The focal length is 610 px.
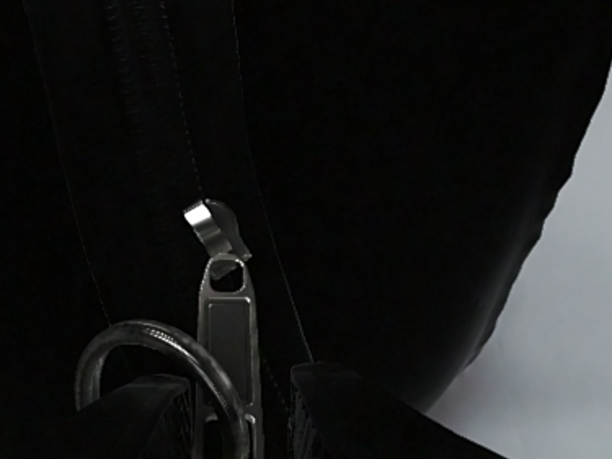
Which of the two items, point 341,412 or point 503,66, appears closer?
point 341,412

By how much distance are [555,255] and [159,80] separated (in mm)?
223

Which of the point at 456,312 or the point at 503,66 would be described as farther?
the point at 456,312

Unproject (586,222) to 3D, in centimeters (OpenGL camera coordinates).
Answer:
(11.8, 0.4, -27.2)

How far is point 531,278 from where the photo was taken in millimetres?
258

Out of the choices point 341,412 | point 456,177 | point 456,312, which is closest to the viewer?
point 341,412

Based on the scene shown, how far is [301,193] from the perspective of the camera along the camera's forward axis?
11.7 cm

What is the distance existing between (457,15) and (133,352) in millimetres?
66

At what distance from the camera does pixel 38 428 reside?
0.377 feet

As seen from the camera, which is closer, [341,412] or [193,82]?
[341,412]

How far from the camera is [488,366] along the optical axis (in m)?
0.24

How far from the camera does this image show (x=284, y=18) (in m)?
0.10

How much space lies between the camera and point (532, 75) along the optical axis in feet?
0.31

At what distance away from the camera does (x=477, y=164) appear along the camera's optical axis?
110 millimetres

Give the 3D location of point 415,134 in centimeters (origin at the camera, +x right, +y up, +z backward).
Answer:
(1.9, 1.6, -10.6)

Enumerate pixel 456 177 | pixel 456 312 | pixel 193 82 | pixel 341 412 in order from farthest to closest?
pixel 456 312, pixel 456 177, pixel 193 82, pixel 341 412

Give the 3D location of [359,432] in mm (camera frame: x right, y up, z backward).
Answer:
(4, -14, -45)

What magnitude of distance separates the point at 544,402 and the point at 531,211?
13.1cm

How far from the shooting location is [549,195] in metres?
0.12

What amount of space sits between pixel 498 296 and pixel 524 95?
7.3 centimetres

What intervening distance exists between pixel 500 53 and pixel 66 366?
0.09m

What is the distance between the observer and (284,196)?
11.7 centimetres

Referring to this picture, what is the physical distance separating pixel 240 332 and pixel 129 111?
1.25 inches
